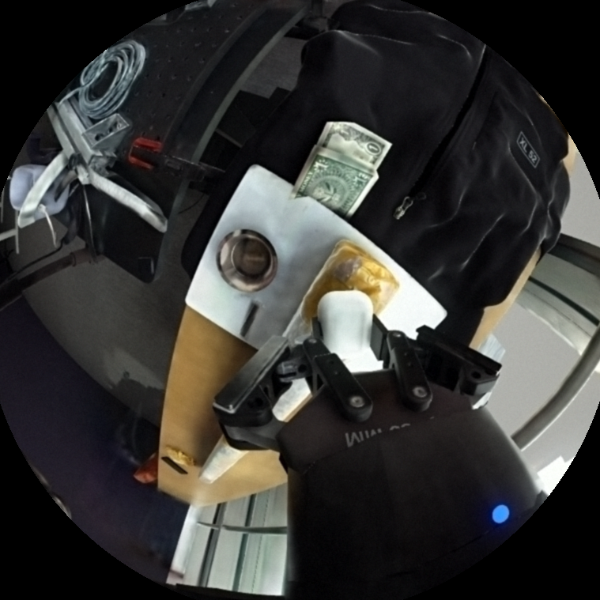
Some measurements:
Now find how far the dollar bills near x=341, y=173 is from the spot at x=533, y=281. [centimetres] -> ~65.6 centimeters
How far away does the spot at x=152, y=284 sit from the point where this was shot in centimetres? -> About 107.5 centimeters.
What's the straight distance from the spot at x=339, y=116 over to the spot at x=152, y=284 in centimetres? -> I get 129.3 centimeters.
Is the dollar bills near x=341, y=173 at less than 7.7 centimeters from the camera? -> no
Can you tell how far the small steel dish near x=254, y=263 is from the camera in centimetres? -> Somewhere near 23.6 centimeters.
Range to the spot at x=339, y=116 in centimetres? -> I'd say 15.4 centimeters.
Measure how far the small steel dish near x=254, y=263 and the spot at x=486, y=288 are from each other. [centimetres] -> ~29.2 centimeters
